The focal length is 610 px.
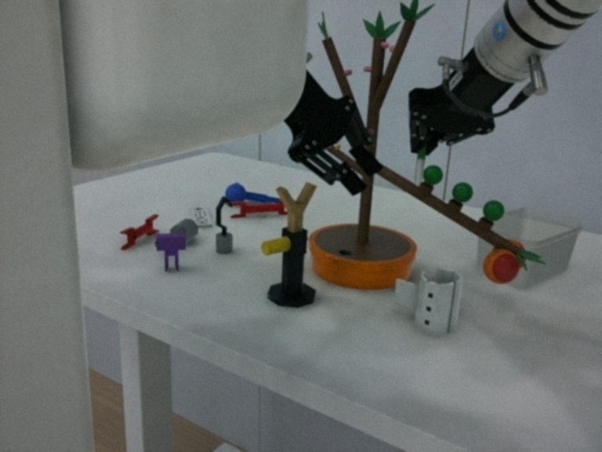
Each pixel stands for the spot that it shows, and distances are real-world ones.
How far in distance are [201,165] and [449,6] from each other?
536 millimetres

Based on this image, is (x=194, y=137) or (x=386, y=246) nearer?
(x=194, y=137)

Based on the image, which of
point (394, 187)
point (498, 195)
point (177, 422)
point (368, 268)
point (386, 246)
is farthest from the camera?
point (177, 422)

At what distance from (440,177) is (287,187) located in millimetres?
456

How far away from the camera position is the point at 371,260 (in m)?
0.697

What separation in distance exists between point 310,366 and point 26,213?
1.217 ft

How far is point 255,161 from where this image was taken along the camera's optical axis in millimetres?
1253

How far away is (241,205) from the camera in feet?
3.006

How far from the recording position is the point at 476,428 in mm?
484

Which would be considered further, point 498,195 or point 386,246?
point 498,195

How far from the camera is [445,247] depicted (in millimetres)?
847

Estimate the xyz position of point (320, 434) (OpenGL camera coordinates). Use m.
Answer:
(0.043, -0.463, -1.368)

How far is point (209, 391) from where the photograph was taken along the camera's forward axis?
154.4 centimetres

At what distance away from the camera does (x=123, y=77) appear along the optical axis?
0.809 feet

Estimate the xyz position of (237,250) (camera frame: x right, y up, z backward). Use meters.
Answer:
(-0.082, -0.032, -0.802)

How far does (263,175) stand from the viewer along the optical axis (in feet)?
3.788

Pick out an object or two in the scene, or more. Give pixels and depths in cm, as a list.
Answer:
- weight (226,249): 78.6 cm
- spreader (139,232): 80.4 cm
- yellow peg (281,244): 64.3 cm
- forked branch prop (302,199): 64.7 cm
- tree (335,249): 72.5 cm
- guard (440,306): 60.6 cm

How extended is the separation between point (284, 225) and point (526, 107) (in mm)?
414
